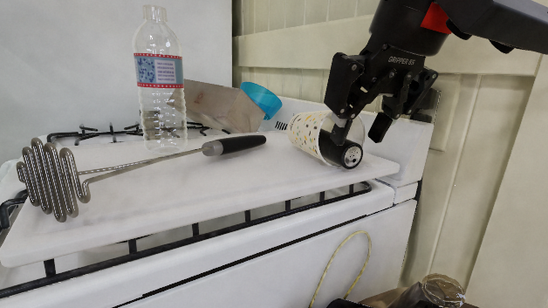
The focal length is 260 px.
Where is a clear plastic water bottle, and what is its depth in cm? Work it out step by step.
Pixel: (161, 133)
Endpoints: (153, 18), (170, 153)
Span in the image = sqrt((170 - 153)**2 + (153 - 18)**2) = 136 px
Actual span ~ 17.9 cm
Distance = focal length * actual span / span in the image = 260 * 17.9 / 136 = 34.2 cm
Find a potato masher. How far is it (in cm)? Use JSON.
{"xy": [44, 167], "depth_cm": 20.6}
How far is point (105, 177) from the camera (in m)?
0.195
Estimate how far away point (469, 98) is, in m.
0.405
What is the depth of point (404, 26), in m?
0.237
